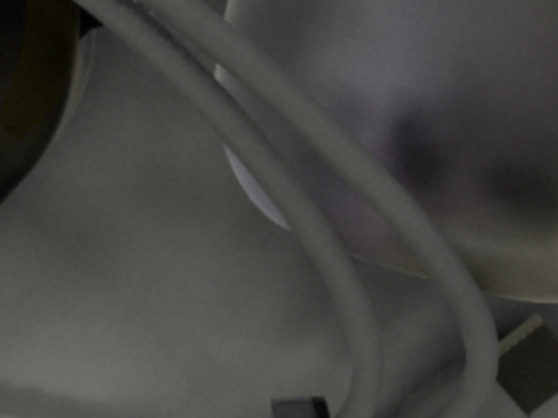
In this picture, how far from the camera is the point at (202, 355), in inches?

9.1 inches from the camera.

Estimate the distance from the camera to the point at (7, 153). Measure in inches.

Around 7.3 inches.

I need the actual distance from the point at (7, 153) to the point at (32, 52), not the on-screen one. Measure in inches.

I'd say 0.6 inches.

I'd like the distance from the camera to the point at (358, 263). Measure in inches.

The camera is 8.9 inches from the point at (358, 263).

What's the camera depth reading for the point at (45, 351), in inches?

It's roughly 9.0 inches from the lens.

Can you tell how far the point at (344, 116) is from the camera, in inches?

About 6.9 inches.

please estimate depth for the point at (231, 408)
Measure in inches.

It's roughly 9.2 inches from the lens.

